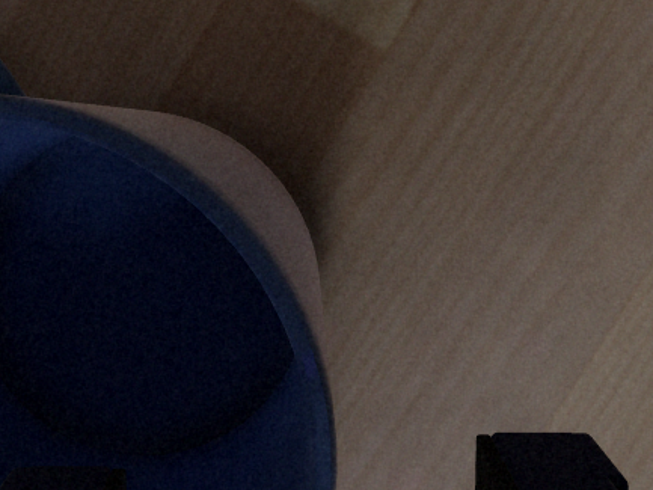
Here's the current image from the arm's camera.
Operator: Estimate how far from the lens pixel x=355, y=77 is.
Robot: roughly 22.3 centimeters
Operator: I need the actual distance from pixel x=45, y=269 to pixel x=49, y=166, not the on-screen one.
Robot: roughly 2.2 centimeters
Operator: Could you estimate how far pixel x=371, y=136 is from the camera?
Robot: roughly 22.5 centimeters
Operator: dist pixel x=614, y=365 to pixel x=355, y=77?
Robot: roughly 8.3 centimeters
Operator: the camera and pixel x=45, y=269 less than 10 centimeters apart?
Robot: no
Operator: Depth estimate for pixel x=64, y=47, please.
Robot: roughly 22.4 centimeters
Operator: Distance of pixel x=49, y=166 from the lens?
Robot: roughly 22.5 centimeters
